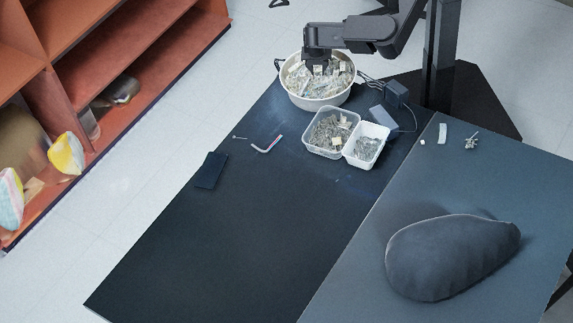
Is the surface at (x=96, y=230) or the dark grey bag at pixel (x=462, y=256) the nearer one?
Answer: the dark grey bag at pixel (x=462, y=256)
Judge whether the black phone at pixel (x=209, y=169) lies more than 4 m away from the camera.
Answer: no
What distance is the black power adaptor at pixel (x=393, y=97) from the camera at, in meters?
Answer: 2.43 m
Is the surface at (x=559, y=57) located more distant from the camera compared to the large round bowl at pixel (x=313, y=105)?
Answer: yes
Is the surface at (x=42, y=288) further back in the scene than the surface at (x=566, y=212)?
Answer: yes
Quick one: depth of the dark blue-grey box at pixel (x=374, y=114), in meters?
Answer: 2.39 m
